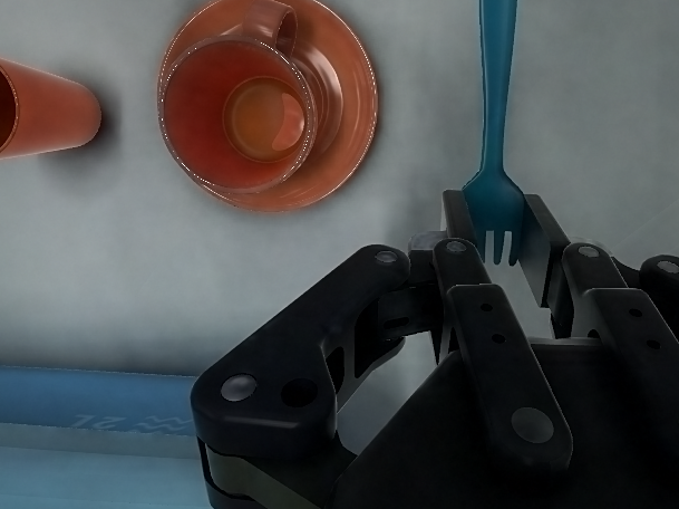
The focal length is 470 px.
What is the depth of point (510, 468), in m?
0.07
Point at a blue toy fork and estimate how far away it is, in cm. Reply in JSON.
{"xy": [494, 205], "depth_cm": 16.1}
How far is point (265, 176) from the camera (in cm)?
20.0
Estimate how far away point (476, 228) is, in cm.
16.3
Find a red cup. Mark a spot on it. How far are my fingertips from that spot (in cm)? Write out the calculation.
Where the fingertips would meet: pixel (488, 215), depth ≈ 16.8 cm
Red cup: pixel (214, 131), depth ≈ 21.0 cm
Ahead = object depth − fingertip depth = 21.0 − 16.8 = 4.2 cm
Right of the fingertips ≈ -11.4 cm
Down from the fingertips ≈ -3.6 cm
Total distance = √(ahead² + right² + down²) = √(4.2² + (-11.4)² + (-3.6)²) = 12.7 cm
